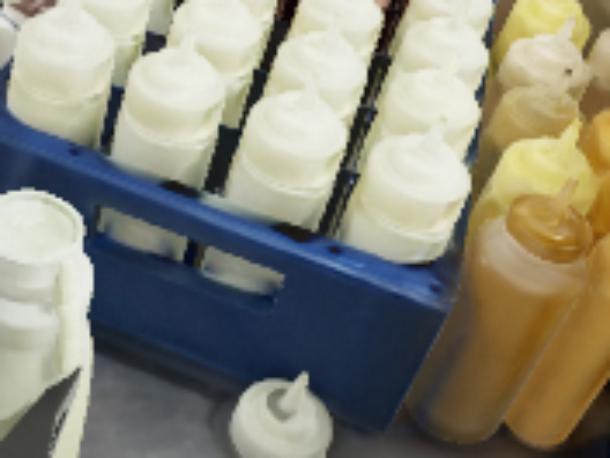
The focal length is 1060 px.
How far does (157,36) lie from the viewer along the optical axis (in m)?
0.687

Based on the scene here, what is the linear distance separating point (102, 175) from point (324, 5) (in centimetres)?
19.4

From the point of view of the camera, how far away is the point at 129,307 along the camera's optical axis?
2.054 feet

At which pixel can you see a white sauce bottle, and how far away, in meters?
(175, 143), 0.573 meters

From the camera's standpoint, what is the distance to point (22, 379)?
340 mm

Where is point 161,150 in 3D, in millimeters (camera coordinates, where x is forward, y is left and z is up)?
(572, 79, 42)

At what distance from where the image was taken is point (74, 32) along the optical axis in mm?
558

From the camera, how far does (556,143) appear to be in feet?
2.020

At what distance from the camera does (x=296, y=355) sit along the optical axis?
619 millimetres

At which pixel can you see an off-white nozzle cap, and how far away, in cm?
(268, 407), 59.6 cm

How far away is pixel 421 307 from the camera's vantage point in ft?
1.886

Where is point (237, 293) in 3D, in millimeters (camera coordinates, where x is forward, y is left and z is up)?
(613, 40, -36)

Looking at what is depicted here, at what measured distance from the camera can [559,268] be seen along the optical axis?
0.573m
